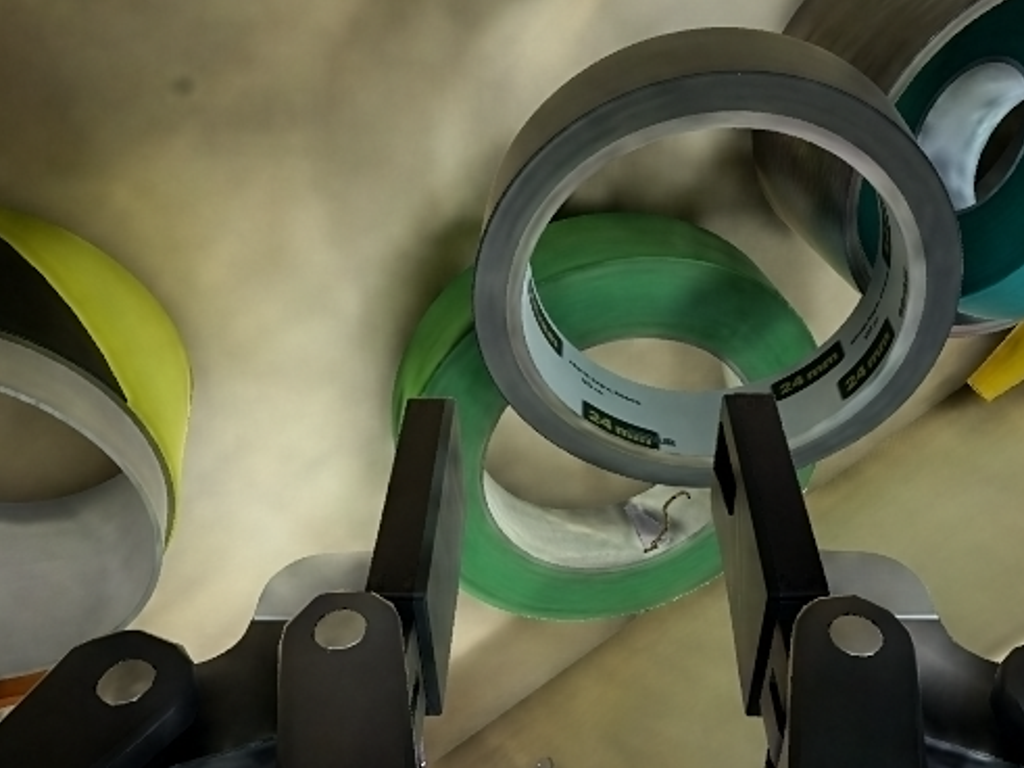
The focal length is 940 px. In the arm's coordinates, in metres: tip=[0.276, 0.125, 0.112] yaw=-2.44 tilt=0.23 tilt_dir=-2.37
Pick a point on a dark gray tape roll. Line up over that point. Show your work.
Dark gray tape roll: pixel (660, 449)
Spot straight below the gripper: (516, 278)
Error right in the picture ≈ 0.030 m
Error up in the picture ≈ -0.044 m
Picture right, in the arm's axes = (cos(yaw), sin(yaw)) = (cos(-2.44), sin(-2.44)) = (-0.764, -0.645)
Picture up, in the arm's axes = (-sin(yaw), cos(yaw)) = (0.645, -0.764)
Move = error right × picture right + error up × picture up = 0.030 × (-0.764, -0.645) + (-0.044) × (0.645, -0.764) = (-0.051, 0.014) m
New position = tip + move = (0.276, 0.125) + (-0.051, 0.014) = (0.225, 0.139) m
Length of the move = √((-0.051)² + 0.014²) = 0.053 m
Lined up already (within 0.02 m)? 0.053 ≥ 0.02, so no
